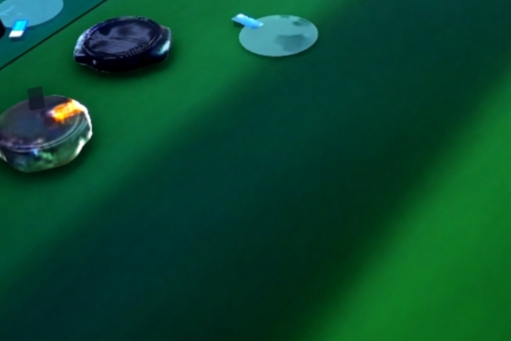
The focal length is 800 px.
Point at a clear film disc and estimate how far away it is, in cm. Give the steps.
Position in the image: (271, 39)
Opposite edges: (239, 35), (317, 36)
Span in pixels = √((317 − 239)² + (36 − 35)²) = 78 px
Real span ≈ 4.4 cm
Depth = focal length × real span / span in pixels = 800 × 4.4 / 78 = 45.1 cm
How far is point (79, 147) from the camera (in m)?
0.376
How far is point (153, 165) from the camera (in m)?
0.371
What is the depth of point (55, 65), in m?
0.446
